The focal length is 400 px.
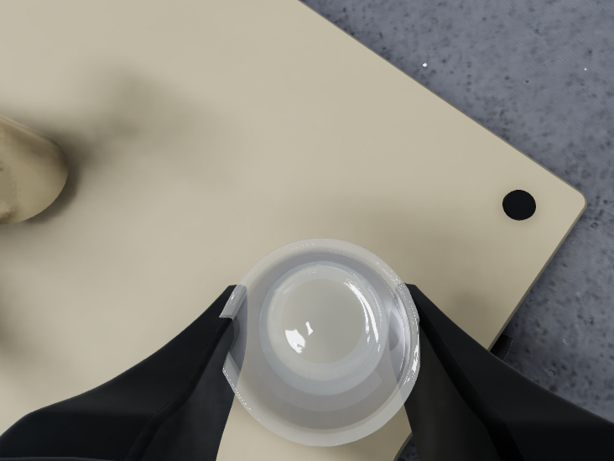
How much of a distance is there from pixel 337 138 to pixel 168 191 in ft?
0.278

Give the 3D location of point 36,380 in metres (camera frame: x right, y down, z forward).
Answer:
(-0.116, 0.064, 0.176)

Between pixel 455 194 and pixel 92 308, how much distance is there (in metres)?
0.172

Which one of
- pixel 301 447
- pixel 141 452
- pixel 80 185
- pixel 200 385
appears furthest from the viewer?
pixel 80 185

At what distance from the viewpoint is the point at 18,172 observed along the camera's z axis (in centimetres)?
15.9

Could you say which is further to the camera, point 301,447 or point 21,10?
point 21,10

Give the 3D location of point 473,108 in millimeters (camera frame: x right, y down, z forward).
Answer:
(89, -65, 207)

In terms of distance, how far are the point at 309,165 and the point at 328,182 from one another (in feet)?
0.041

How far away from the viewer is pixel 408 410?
4.24 inches

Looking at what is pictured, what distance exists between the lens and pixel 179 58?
0.651 ft

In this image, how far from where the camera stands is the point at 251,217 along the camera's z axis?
0.184 m

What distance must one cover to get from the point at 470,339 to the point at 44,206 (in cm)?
17.9

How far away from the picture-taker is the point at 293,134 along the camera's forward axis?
0.624 feet

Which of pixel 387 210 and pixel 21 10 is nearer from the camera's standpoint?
pixel 387 210

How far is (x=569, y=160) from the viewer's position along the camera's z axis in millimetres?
202

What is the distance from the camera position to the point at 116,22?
20.3cm

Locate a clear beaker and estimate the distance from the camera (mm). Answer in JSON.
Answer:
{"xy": [347, 311], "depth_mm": 134}

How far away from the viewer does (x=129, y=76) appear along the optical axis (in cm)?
19.7
